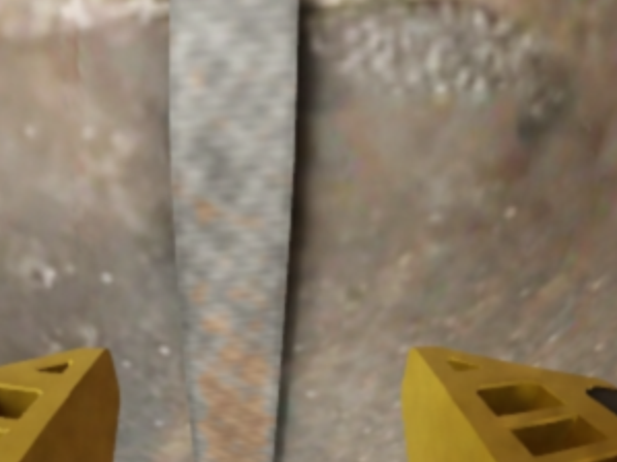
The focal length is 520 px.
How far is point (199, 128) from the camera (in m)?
0.102
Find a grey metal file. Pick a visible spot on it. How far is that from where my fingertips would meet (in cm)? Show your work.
Where the fingertips would meet: pixel (260, 369), depth ≈ 8.9 cm
Grey metal file: pixel (230, 139), depth ≈ 10.3 cm
Forward = object depth - fingertip depth = 10.3 - 8.9 = 1.4 cm
Right of the fingertips ≈ -0.6 cm
Down from the fingertips ≈ -4.2 cm
Straight-line distance = √(forward² + right² + down²) = √(1.4² + (-0.6)² + (-4.2)²) = 4.5 cm
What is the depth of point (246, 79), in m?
0.098
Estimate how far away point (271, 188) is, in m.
0.107
